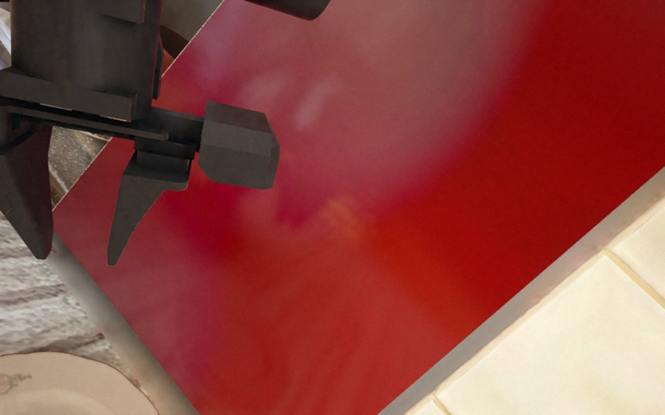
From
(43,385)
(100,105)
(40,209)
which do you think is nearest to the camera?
(100,105)

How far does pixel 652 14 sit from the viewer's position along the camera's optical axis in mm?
307

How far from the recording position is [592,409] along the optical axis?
31.9 centimetres

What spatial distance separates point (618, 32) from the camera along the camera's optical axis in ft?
1.026

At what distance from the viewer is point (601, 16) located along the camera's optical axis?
31.5 centimetres

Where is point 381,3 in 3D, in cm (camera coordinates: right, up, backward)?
(4.3, 17.9, -35.5)

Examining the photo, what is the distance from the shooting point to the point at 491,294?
13.23 inches

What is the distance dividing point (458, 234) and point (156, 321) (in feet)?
1.010

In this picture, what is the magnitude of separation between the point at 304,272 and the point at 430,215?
124 mm

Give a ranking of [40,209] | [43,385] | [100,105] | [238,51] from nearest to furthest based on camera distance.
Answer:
[100,105]
[40,209]
[43,385]
[238,51]

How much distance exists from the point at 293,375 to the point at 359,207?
0.552ft

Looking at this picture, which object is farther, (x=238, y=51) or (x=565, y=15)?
(x=238, y=51)

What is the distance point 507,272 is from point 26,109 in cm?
33.3

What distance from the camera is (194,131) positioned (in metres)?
0.211

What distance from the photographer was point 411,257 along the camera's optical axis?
351 millimetres

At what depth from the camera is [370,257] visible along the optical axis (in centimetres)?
36.0

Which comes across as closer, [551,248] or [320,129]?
[551,248]

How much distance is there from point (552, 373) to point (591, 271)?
0.288 feet

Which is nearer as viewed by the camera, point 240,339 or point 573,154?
point 573,154

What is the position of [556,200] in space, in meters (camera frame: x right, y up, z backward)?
(0.179, 0.006, -0.324)

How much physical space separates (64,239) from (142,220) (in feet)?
0.328

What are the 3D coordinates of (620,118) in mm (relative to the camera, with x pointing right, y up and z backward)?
(222, 69, -313)

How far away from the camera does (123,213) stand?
8.04 inches
